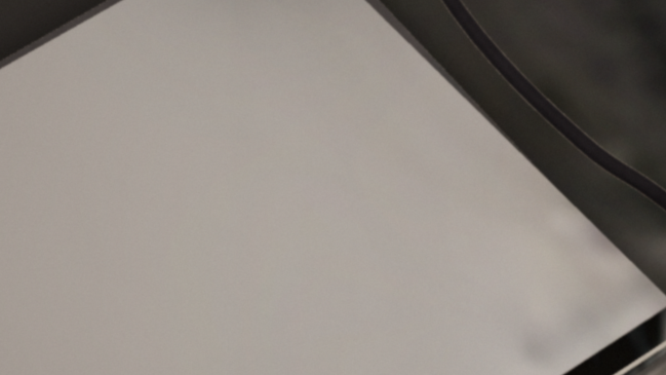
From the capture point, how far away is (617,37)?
64.6 cm

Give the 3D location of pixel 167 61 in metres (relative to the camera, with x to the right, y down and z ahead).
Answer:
(-0.033, -0.025, 0.620)

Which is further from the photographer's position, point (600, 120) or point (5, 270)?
point (600, 120)

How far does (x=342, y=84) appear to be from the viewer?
61.8 cm

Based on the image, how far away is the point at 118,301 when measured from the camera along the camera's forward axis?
1.935 ft

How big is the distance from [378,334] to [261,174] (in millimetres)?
42

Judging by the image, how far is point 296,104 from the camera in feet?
2.019

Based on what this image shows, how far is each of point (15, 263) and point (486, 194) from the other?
0.092 m

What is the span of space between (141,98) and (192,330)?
2.13 inches

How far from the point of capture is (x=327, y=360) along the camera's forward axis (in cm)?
58.4

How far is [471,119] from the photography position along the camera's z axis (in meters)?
0.615

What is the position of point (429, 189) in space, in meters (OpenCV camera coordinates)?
(0.019, 0.000, 0.605)

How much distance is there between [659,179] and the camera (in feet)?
2.058

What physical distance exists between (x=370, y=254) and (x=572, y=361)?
0.145 feet

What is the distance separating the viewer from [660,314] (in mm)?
592

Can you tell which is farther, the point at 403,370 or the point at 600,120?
the point at 600,120

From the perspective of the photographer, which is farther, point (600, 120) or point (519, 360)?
point (600, 120)

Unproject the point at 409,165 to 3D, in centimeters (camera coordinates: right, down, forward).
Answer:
(1.5, -0.4, 60.8)

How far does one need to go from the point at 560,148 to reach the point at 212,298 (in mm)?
85

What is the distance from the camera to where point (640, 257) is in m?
0.617

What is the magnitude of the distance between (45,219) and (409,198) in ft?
0.232
